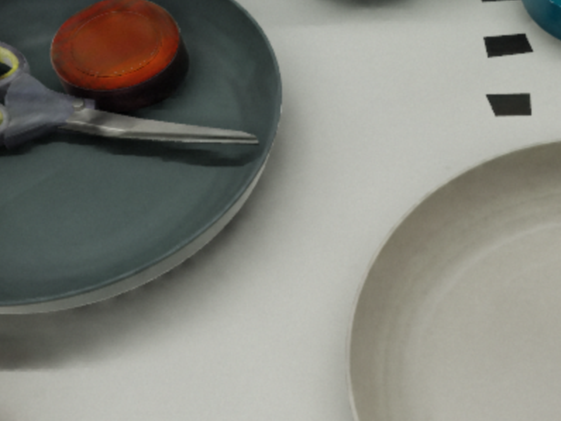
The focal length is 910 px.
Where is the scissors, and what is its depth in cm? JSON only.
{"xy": [14, 121], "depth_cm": 51.0}
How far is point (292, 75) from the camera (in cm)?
55.0
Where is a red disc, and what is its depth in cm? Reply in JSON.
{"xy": [127, 38], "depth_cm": 52.9}
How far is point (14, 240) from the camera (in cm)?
48.4
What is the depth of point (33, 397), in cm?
44.0
